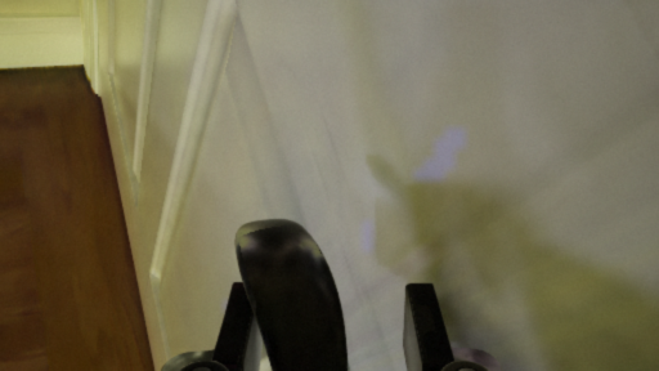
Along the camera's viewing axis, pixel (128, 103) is 76.3 centimeters out.
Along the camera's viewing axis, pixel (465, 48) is 14.6 centimeters out.
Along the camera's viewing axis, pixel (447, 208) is 16.2 centimeters out.
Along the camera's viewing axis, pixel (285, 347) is 14.2 centimeters out.
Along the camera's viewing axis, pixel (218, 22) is 35.4 centimeters out.
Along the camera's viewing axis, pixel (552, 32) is 12.1 centimeters out.
